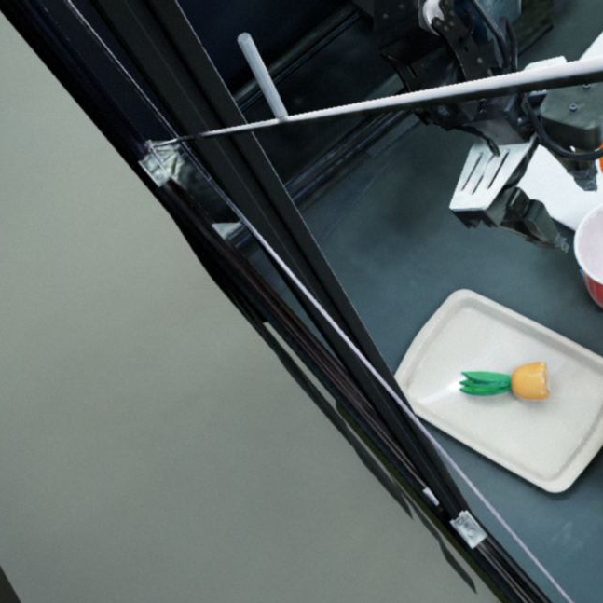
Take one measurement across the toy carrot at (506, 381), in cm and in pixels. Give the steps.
Actual size ~ 9.5 cm
Endpoints: (462, 381), (549, 381)
Size in the image = 549 - 462 = 87 px
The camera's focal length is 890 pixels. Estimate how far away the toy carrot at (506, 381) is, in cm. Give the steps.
Depth = focal length * actual size / size in the image = 890 * 9.5 / 87 = 97.2 cm
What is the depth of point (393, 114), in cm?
108.8
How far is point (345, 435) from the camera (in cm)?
145.8
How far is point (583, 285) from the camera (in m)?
0.962
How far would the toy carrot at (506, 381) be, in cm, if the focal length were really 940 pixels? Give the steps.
Depth = focal length * actual size / size in the image = 940 * 9.5 / 87 = 102.6 cm
